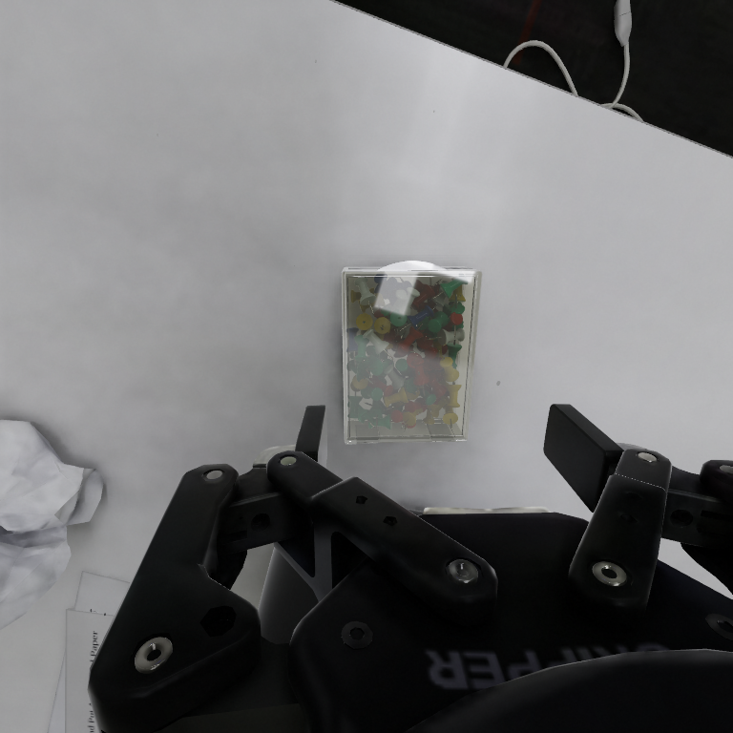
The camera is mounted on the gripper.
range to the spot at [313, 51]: 18.9 centimeters.
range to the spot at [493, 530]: 9.2 centimeters.
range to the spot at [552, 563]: 8.3 centimeters.
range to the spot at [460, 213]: 21.4 centimeters.
